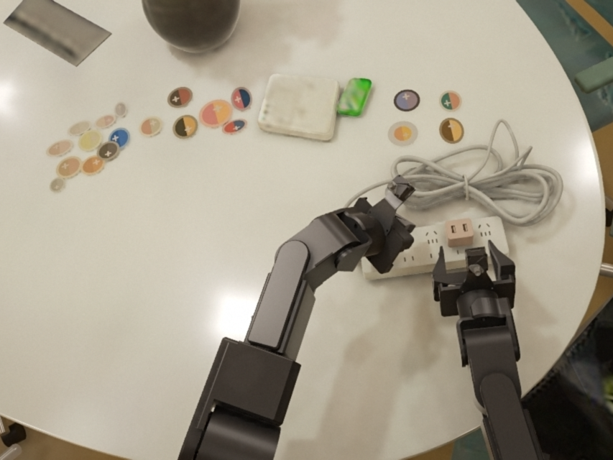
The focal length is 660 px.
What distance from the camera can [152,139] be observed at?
1.31m

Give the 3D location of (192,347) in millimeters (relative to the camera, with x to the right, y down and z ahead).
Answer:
(-185, 192, 1080)

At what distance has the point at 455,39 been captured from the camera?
4.242 ft

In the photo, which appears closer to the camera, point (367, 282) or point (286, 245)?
point (286, 245)

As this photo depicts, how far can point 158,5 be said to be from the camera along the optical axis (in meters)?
1.28

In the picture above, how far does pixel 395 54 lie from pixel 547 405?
700mm

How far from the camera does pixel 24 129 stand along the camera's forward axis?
1.39 meters

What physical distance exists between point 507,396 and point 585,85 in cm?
73.8

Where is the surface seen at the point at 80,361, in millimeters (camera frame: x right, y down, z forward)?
(-379, 220, 1104)

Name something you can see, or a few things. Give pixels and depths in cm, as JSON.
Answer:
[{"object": "grey metal plate", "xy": [66, 37], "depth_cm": 150.1}, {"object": "round token", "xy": [220, 109], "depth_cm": 131.2}, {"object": "grey cable coil", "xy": [496, 178], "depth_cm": 107.9}, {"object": "small green block", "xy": [354, 91], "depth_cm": 125.2}, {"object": "small white box", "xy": [310, 117], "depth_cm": 123.5}]

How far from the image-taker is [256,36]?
4.579 ft

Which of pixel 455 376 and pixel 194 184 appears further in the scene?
pixel 194 184

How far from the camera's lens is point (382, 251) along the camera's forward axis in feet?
3.15

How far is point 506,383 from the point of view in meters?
0.83

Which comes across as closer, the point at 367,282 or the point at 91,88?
the point at 367,282

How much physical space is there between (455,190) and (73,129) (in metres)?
0.79

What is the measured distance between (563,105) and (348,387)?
2.041 ft

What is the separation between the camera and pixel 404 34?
4.337 ft
